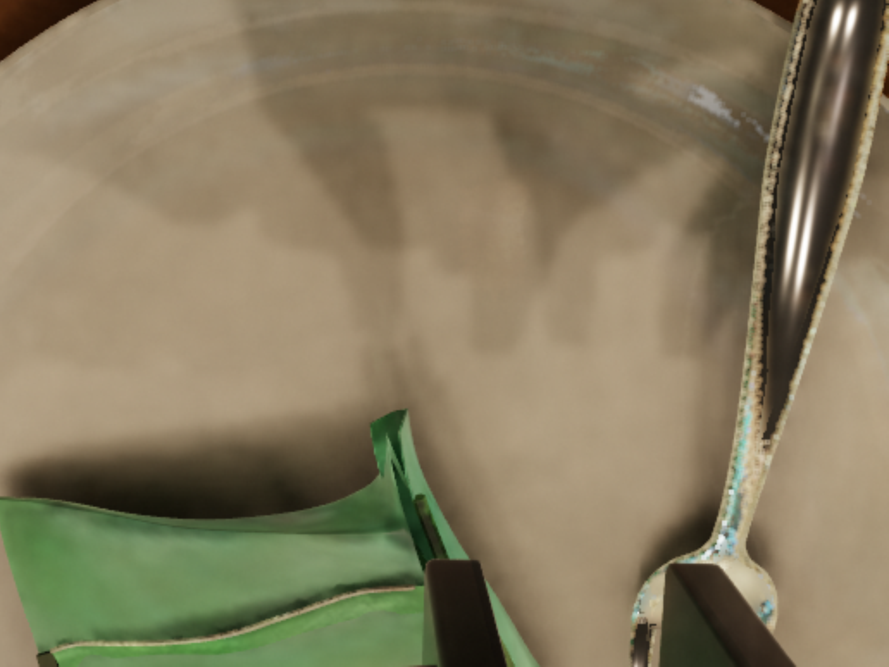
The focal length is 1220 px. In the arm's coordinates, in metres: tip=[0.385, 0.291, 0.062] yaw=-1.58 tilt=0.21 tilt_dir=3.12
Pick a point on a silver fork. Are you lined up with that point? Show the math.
Silver fork: at (795, 183)
Going straight down, the gripper lands at: (507, 400)
Gap right in the picture ≈ 0.038 m
Gap up in the picture ≈ 0.051 m
Picture right, in the arm's axes = (cos(yaw), sin(yaw)) = (cos(-1.58), sin(-1.58)) = (-0.009, -1.000)
Picture up, in the arm's axes = (-sin(yaw), cos(yaw)) = (1.000, -0.009)
Move = gap right × picture right + gap up × picture up = 0.038 × (-0.009, -1.000) + 0.051 × (1.000, -0.009) = (0.051, -0.038) m
Target = tip + move = (0.385, 0.291) + (0.051, -0.038) = (0.436, 0.253) m
Length of the move = √(0.051² + (-0.038)²) = 0.064 m
Lined up (within 0.02 m)? 0.064 ≥ 0.02, so no
